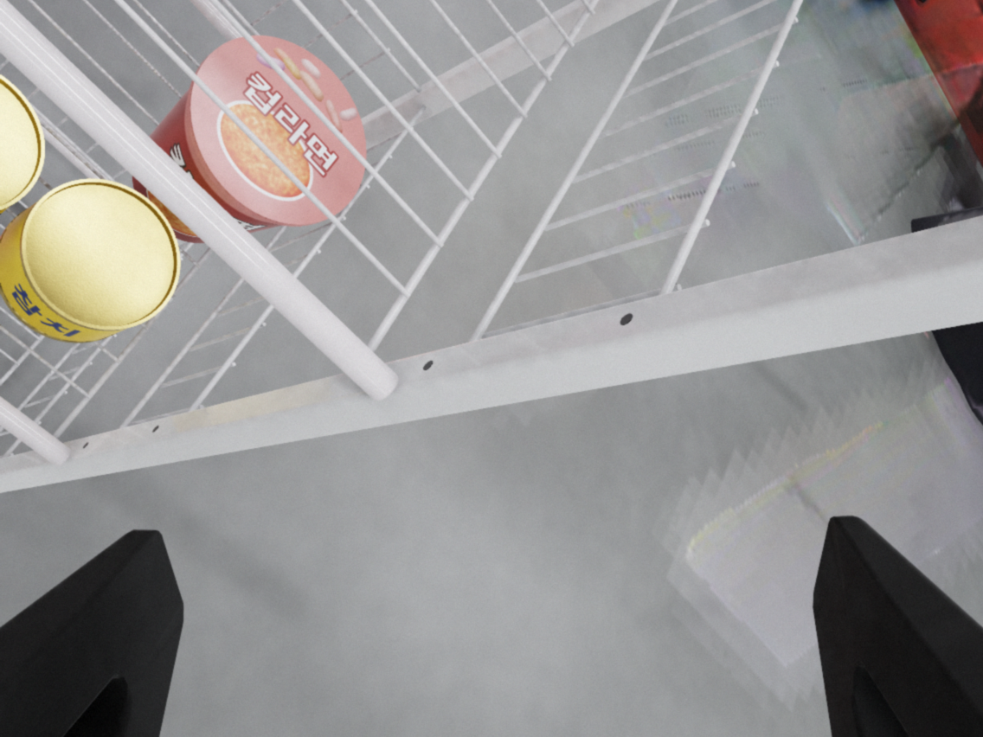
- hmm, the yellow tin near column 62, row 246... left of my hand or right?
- Left.
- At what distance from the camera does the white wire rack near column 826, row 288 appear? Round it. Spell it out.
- Twenty centimetres.
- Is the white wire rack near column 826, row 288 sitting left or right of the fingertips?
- Right.
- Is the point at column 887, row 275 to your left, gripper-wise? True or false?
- False.
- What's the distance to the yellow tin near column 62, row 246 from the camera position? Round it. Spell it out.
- Forty-seven centimetres.
